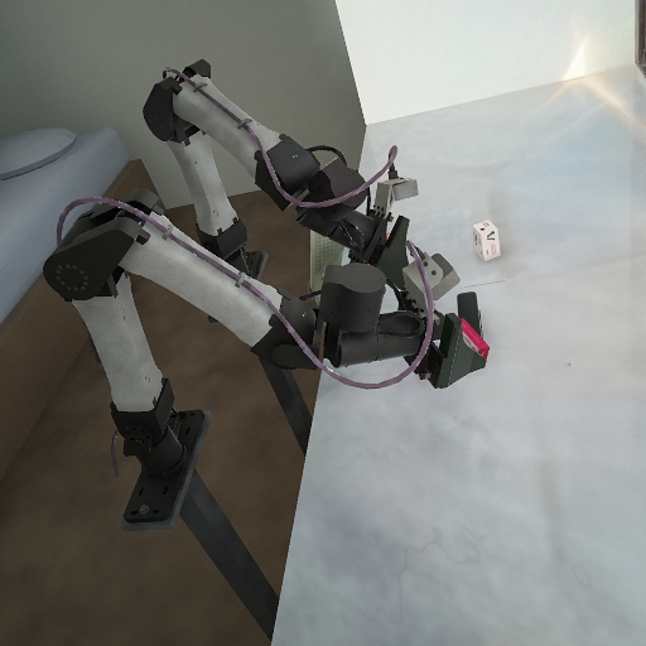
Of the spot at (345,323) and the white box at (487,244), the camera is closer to the spot at (345,323).
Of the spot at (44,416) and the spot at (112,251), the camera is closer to the spot at (112,251).
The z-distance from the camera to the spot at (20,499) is 6.2 feet.
